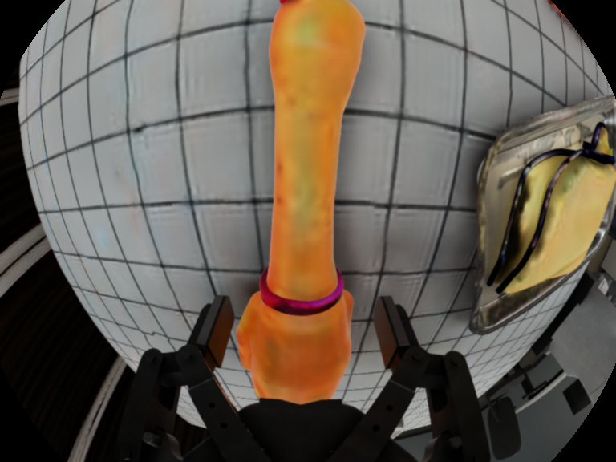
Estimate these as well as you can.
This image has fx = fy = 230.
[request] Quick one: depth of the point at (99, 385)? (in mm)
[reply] Approximately 381 millimeters
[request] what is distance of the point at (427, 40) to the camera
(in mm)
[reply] Approximately 77 millimeters
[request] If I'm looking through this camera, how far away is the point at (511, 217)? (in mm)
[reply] Approximately 112 millimeters
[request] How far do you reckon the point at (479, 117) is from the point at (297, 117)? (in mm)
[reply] Approximately 106 millimeters
